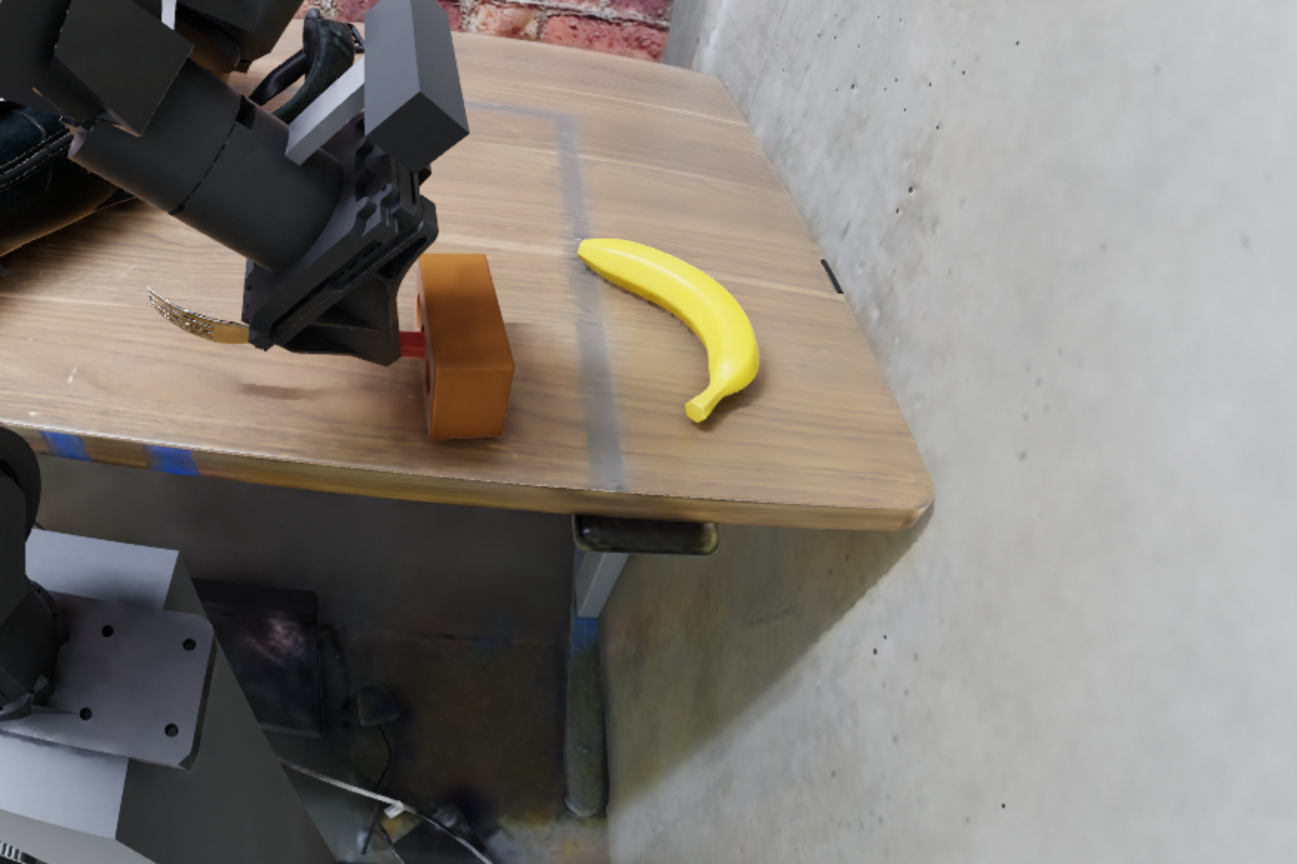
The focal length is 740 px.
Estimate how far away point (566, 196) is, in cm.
60.6
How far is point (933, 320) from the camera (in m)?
0.461
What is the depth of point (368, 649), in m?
1.169
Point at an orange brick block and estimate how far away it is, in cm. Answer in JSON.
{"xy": [445, 314], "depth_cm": 38.1}
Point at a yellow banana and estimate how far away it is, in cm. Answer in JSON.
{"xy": [721, 328], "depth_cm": 46.3}
